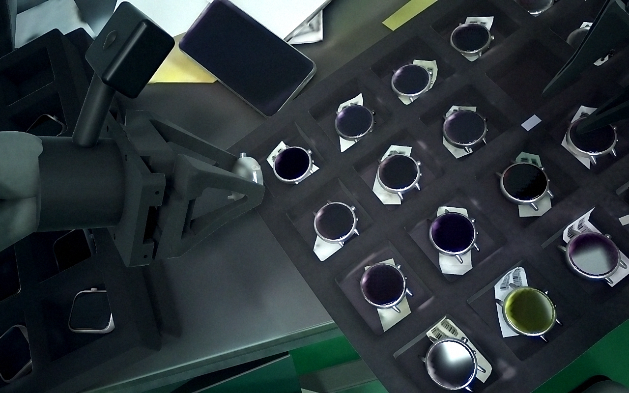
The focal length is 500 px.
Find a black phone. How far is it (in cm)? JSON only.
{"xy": [264, 73], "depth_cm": 55.8}
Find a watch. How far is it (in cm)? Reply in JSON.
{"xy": [408, 88], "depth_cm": 50.6}
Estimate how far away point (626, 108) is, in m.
0.32
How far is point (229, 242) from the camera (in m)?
0.51
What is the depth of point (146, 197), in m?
0.28
